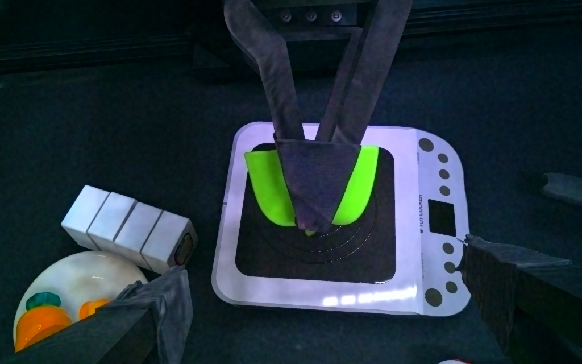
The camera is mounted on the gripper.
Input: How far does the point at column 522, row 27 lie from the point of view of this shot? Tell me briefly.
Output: I'd say 538 millimeters.
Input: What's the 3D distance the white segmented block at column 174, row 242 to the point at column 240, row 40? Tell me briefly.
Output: They're about 259 millimeters apart.
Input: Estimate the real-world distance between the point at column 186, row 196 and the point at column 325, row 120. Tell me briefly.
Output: I get 253 millimeters.
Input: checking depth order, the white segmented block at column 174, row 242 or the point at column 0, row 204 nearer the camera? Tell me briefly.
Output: Closer: the white segmented block at column 174, row 242
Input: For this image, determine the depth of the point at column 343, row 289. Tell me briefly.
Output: Estimated at 377 millimeters.
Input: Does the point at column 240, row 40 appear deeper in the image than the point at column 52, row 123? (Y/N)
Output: N
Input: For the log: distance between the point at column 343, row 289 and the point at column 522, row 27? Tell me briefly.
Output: About 332 millimeters.
